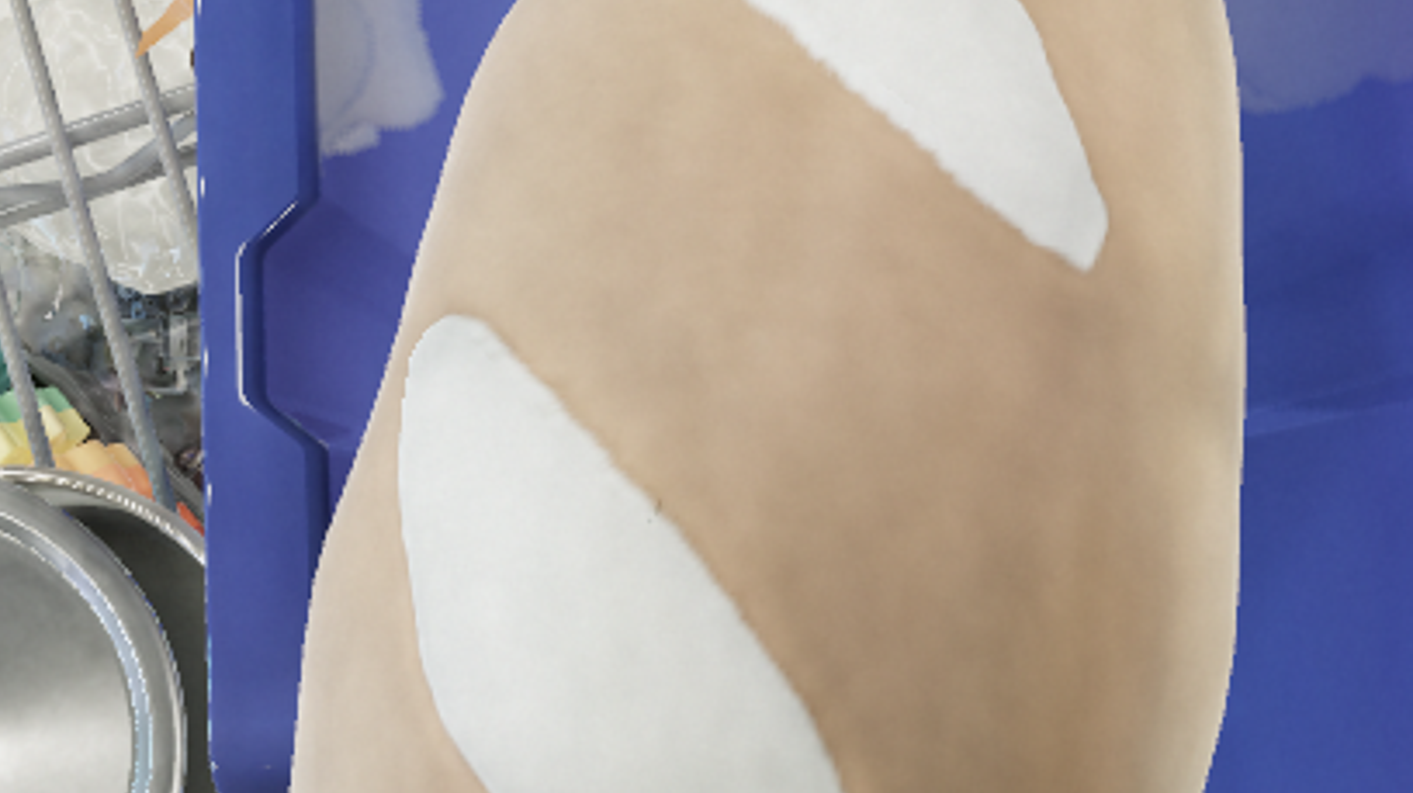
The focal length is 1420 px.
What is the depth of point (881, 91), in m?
0.087
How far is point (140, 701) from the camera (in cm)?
23.9
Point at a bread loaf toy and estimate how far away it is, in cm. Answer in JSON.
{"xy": [753, 486], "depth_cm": 7.6}
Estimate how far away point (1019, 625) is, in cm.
7.8
